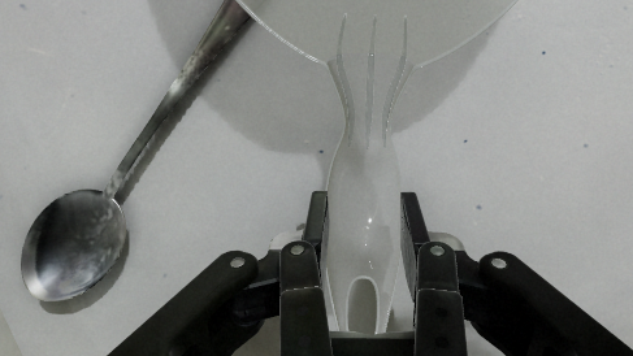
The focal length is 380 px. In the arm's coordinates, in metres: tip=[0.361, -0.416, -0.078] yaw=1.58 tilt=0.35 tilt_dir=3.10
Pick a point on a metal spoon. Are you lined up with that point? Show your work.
Metal spoon: at (83, 224)
Going straight down, the gripper lands at: (361, 200)
Offset right in the picture ≈ -0.135 m
Offset up in the picture ≈ -0.011 m
Picture right, in the arm's axes = (cos(yaw), sin(yaw)) = (cos(1.58), sin(1.58)) = (-0.009, 1.000)
Picture up, in the arm's axes = (-sin(yaw), cos(yaw)) = (-1.000, -0.009)
Move = offset right × picture right + offset up × picture up = -0.135 × (-0.009, 1.000) + (-0.011) × (-1.000, -0.009) = (0.012, -0.135) m
Target = tip + move = (0.361, -0.416) + (0.012, -0.135) = (0.373, -0.551) m
Distance to move = √(0.012² + (-0.135)²) = 0.136 m
Lined up (within 0.02 m)? 0.136 ≥ 0.02, so no
